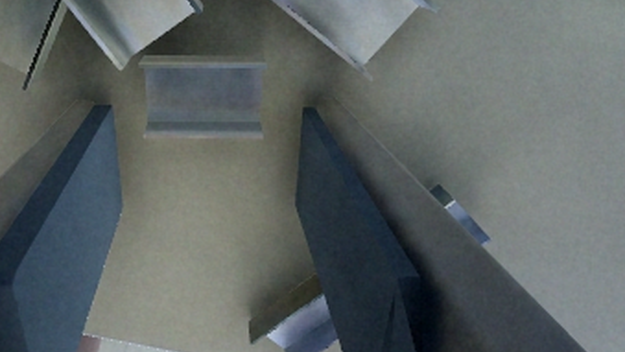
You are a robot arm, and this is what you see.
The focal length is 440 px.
what is distance of the spot at pixel (x=244, y=100) to the camera
1: 12 cm 2: 7 cm
2
How far off is the short metal channel @ (x=196, y=89) from whoever took this picture?
1: 18 cm 2: 11 cm 3: 7 cm 4: 4 cm
3
Along the viewing direction, how far away is the spot at pixel (x=496, y=4)?
1: 3 cm 2: 4 cm 3: 5 cm 4: 8 cm
4
The spot at pixel (x=310, y=113) from the short metal channel @ (x=196, y=89), distance?
1: 3 cm 2: 2 cm
2
For this image, is the spot at pixel (x=30, y=113) less than 3 cm away from the camera?
1: No 2: Yes
1
